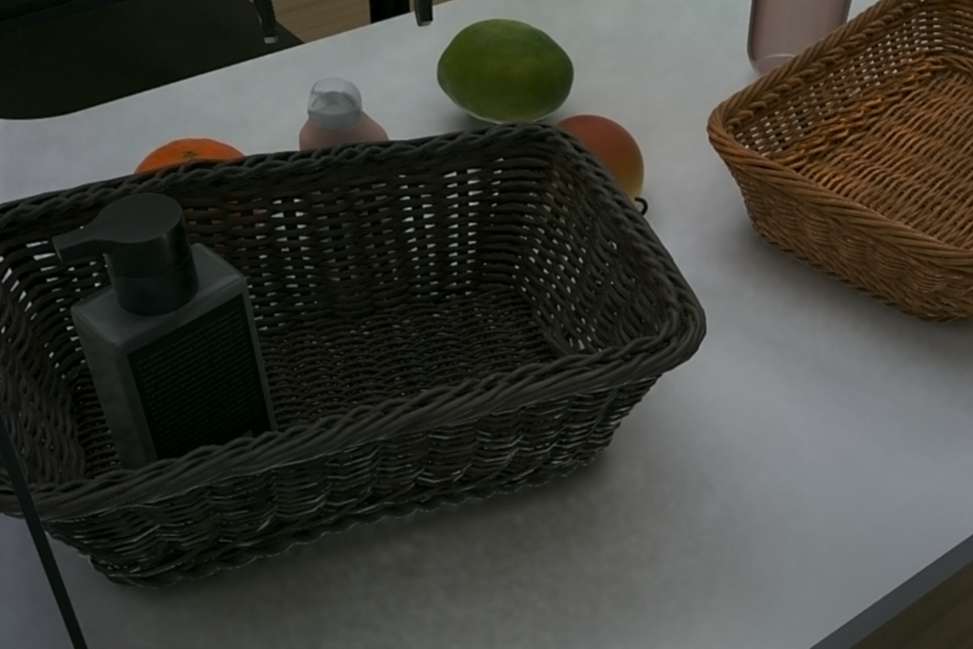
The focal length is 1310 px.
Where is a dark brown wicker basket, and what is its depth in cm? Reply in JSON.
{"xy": [461, 448], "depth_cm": 54.5}
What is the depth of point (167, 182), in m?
0.600
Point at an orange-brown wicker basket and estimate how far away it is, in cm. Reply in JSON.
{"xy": [837, 232], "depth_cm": 70.3}
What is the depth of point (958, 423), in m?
0.658
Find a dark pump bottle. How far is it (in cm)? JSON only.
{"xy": [155, 344], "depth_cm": 50.4}
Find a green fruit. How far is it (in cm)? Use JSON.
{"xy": [482, 53], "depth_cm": 80.2}
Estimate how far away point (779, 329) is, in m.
0.707
